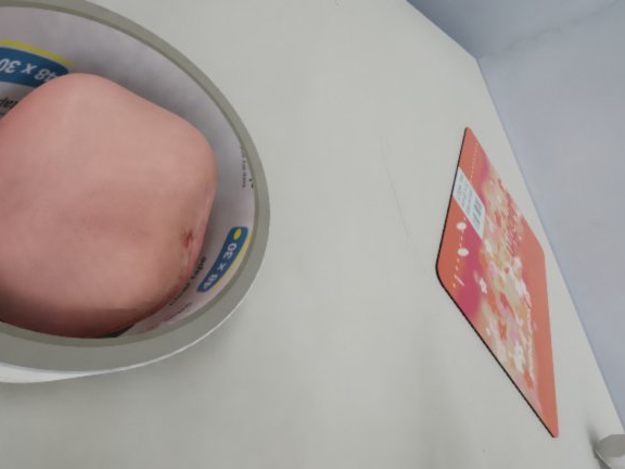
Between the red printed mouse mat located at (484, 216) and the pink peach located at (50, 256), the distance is 403mm.
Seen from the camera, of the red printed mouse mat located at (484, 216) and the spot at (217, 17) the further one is the red printed mouse mat located at (484, 216).
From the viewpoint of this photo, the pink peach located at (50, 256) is 60mm away.
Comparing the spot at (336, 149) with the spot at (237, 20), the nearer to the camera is the spot at (237, 20).
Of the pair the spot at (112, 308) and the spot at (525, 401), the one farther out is the spot at (525, 401).
